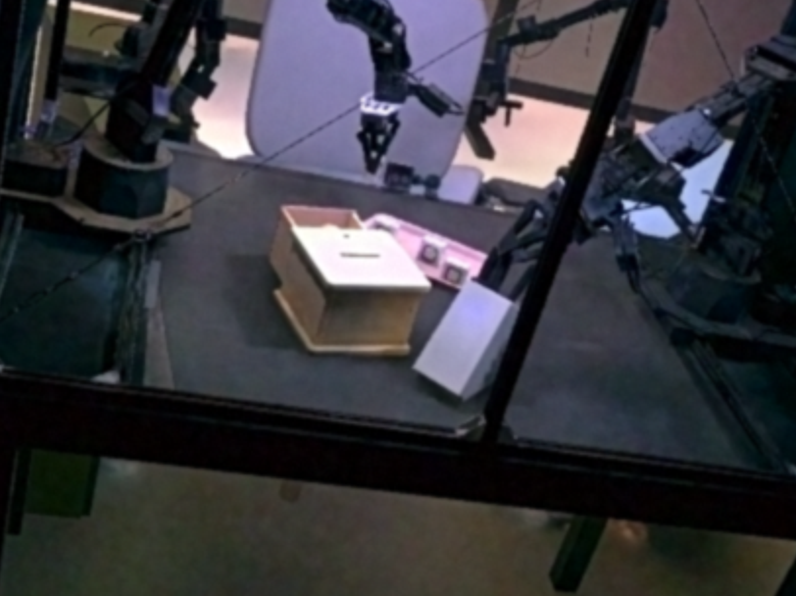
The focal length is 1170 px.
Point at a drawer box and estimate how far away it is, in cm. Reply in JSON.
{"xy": [316, 297], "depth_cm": 150.7}
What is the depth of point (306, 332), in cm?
153.2
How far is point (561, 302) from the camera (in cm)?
184.4
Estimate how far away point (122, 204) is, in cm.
160.4
